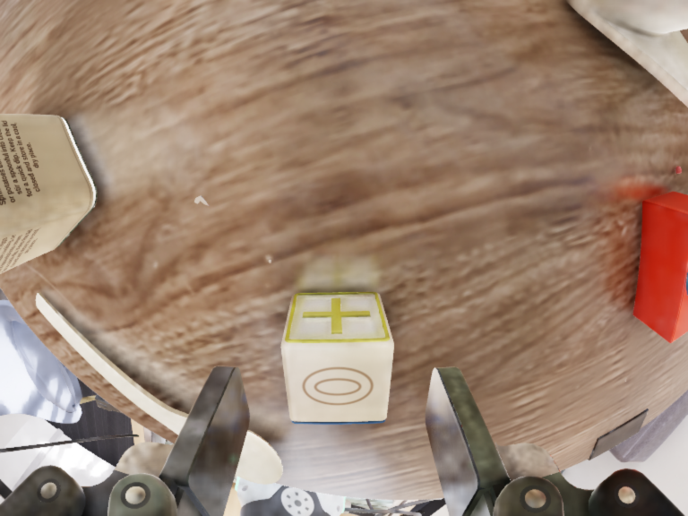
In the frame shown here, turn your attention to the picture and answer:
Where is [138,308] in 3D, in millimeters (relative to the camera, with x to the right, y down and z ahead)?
(-82, 20, 112)

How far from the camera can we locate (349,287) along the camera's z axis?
0.108 metres

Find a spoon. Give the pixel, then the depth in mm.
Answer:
[171, 416], 117 mm

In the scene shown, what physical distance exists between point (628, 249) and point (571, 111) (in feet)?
0.218

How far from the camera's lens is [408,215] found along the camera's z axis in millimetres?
100

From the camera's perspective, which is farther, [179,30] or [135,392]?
[135,392]

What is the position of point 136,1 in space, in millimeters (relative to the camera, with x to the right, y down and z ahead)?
(-74, -91, 74)

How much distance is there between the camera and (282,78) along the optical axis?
87mm

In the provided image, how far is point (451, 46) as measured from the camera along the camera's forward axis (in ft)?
0.271

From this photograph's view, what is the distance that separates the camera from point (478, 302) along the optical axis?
0.362 feet

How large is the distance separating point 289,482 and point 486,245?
0.154m

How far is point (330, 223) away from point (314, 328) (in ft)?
0.109

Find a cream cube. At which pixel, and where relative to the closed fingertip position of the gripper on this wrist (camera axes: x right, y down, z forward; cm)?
(317, 370), offset (-0.5, -0.7, -0.3)

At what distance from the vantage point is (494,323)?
0.113 metres

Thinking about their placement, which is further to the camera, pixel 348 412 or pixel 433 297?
pixel 433 297

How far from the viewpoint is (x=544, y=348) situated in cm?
11.8

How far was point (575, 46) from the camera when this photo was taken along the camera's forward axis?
79 millimetres

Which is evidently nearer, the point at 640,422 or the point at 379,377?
the point at 379,377

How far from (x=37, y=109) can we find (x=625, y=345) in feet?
0.978
